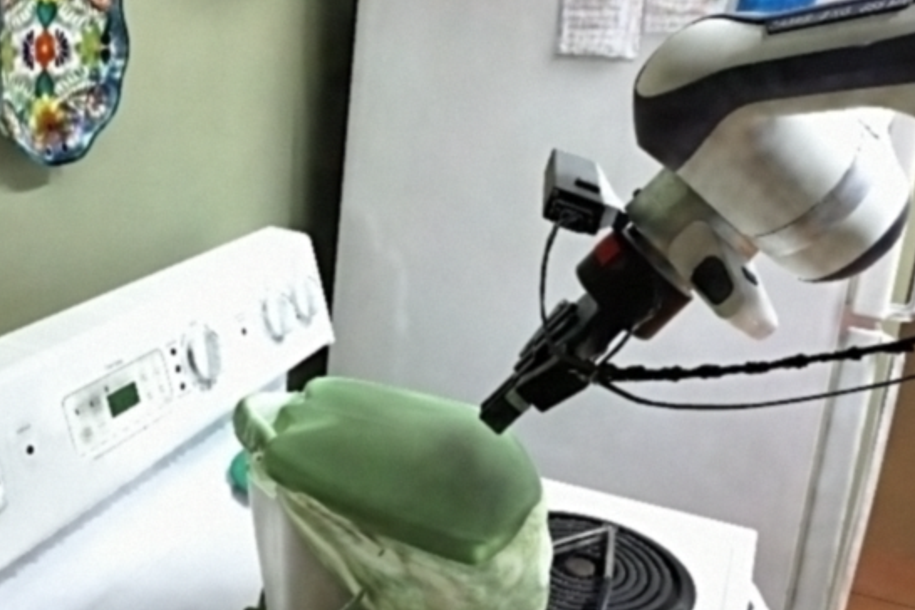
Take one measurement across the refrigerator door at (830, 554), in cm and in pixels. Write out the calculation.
Actual size ≈ 7.1 cm
Opposite edges: (801, 548), (857, 560)
Apparent size = sqrt((857 - 801)^2 + (560 - 548)^2) = 57 px
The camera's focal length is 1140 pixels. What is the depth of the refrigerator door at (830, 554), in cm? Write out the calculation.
Distance = focal length * actual size / apparent size = 1140 * 7.1 / 57 = 142.0 cm
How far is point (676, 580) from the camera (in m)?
1.18
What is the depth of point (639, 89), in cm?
67.3
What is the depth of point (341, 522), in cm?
74.4
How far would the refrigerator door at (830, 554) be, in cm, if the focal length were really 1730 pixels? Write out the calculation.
Distance = focal length * actual size / apparent size = 1730 * 7.1 / 57 = 215.5 cm
